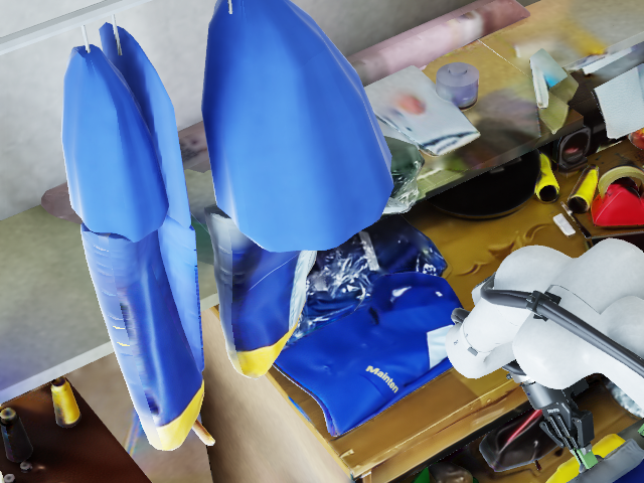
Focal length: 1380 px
**does pixel (311, 306) exceed 2 metres in distance from the camera**
yes

**Along the optical axis, what's the offset from pixel (229, 284) to the yellow thread spool at (68, 413)? Use a full sentence.**
The depth gap between pixel (229, 284) and the farther yellow thread spool at (68, 413) is 0.52 metres.

**Is pixel (612, 56) or the folded blue shirt at (373, 353) the nearer one? Use a full sentence.**
Pixel (612, 56) and the folded blue shirt at (373, 353) differ in depth, and the closer of them is the folded blue shirt at (373, 353).

**Which sits further from the lens, pixel (283, 210) or the bluish-purple short cylinder at (455, 85)? Use a full sentence.**
Of the pair the bluish-purple short cylinder at (455, 85) and pixel (283, 210), the one farther out is the bluish-purple short cylinder at (455, 85).

**Report the depth value at pixel (585, 259). Tell me briefly.**
Looking through the camera, pixel (585, 259) is about 1.82 metres away.

**From the viewpoint of this shot, is pixel (13, 414) under 4.2 metres away?**
yes

